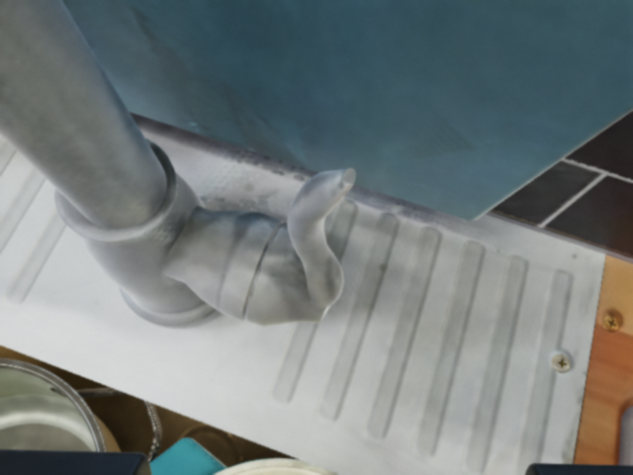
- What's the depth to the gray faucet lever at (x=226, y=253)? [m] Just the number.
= 0.138
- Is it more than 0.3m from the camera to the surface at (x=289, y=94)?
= no
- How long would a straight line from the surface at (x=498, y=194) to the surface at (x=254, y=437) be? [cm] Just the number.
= 11.9
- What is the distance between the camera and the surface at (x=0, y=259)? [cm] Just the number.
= 19.9
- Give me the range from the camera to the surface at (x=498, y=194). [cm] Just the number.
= 13.4
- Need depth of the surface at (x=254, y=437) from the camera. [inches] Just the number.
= 7.1
